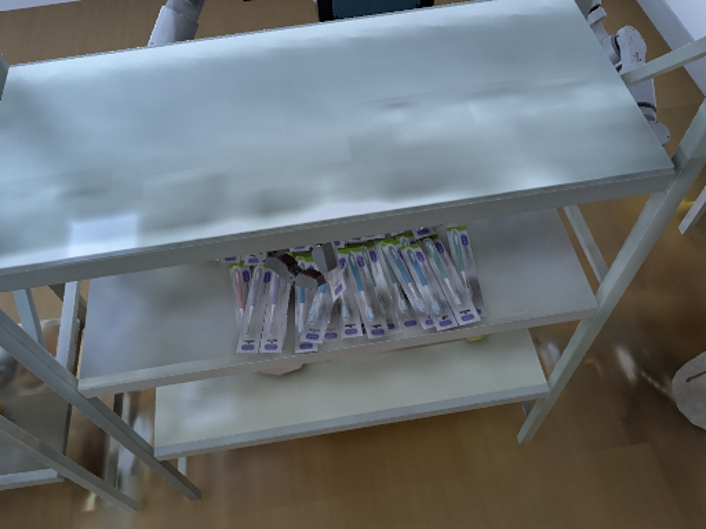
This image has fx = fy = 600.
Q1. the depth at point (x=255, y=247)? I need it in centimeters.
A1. About 92.6 cm.

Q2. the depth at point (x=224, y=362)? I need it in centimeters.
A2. About 124.5 cm.

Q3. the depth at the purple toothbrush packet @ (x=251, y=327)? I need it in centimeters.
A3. About 125.3 cm.

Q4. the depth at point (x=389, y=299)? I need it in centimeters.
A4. About 130.6 cm.

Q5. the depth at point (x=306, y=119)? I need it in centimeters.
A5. About 102.9 cm.

